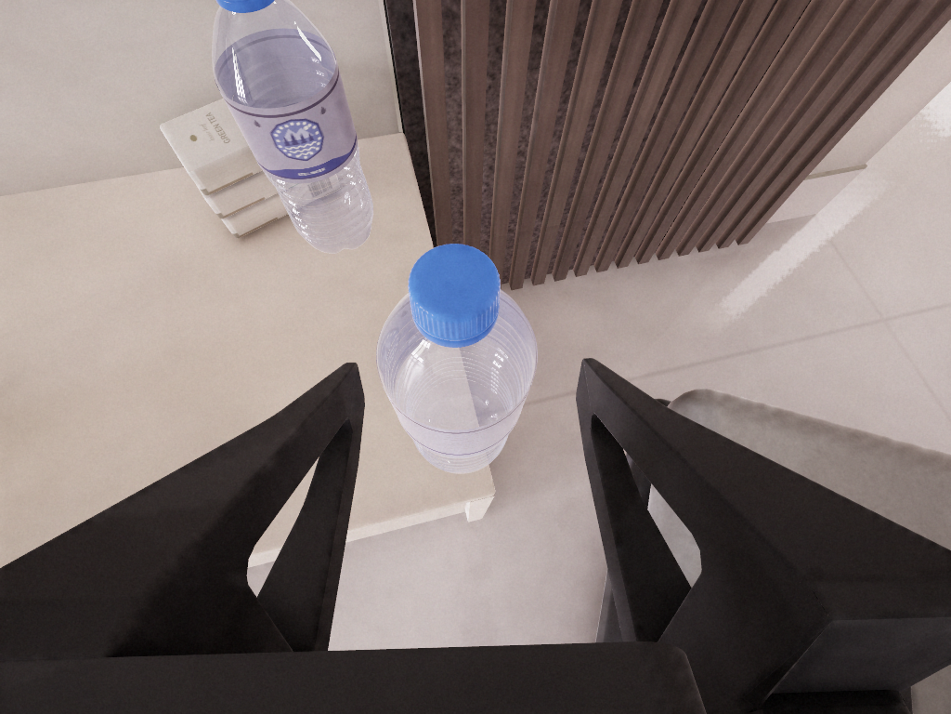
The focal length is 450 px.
For the fingers to line up with the clear water bottle near (x=484, y=389), the hand should shift 0.005 m right.
The lateral move that lines the hand up with the spot at pixel (x=580, y=140) is 0.120 m right.
Of the two candidates, the spot at pixel (x=165, y=25) and the spot at pixel (x=482, y=324), the one nearest the TCP is the spot at pixel (x=482, y=324).
